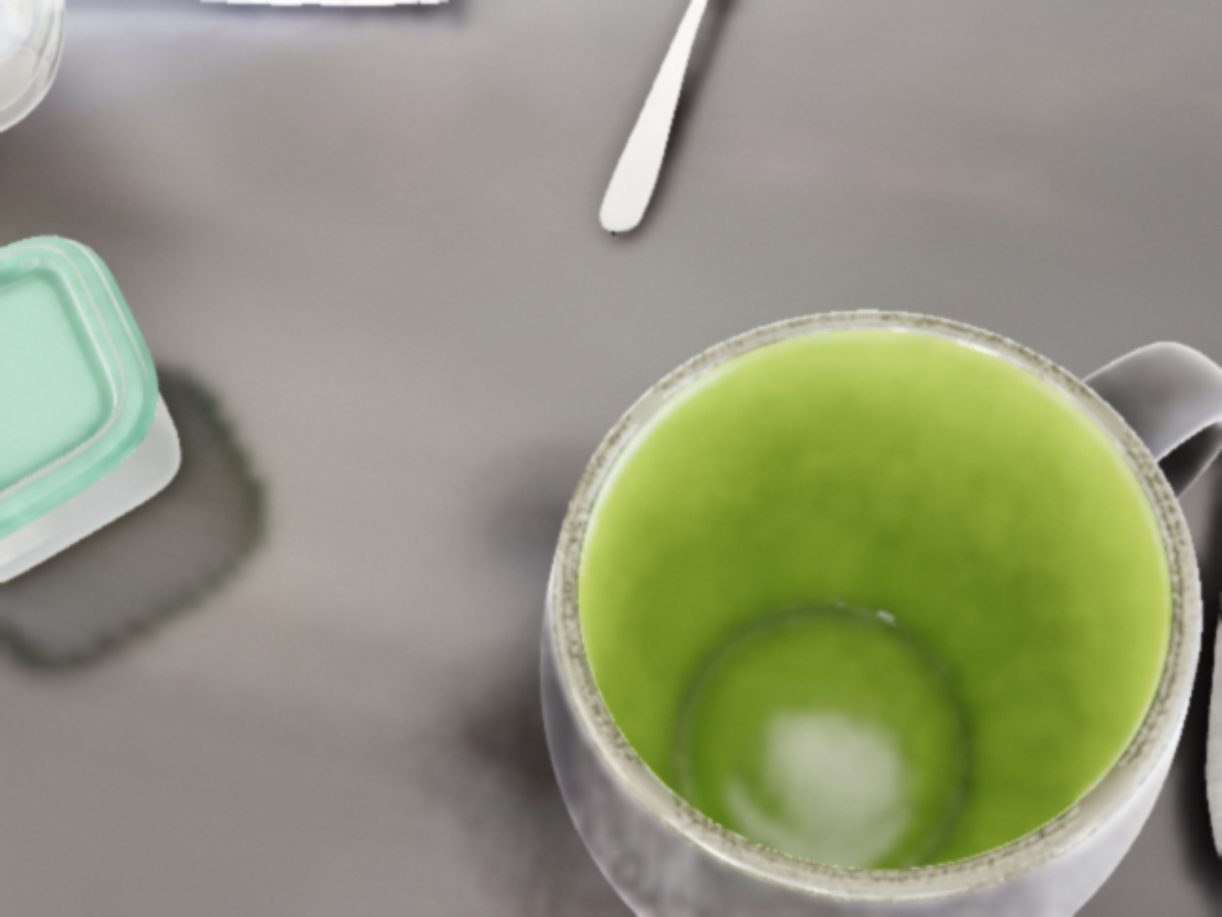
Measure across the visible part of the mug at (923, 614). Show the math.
Physical size ≈ 8.6 cm
Opposite edges: (544, 614), (1200, 614)
Size in pixels = 1200 - 544 = 656 px
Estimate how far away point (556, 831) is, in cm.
24.2
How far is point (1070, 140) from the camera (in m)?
0.318
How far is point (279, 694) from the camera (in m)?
0.266
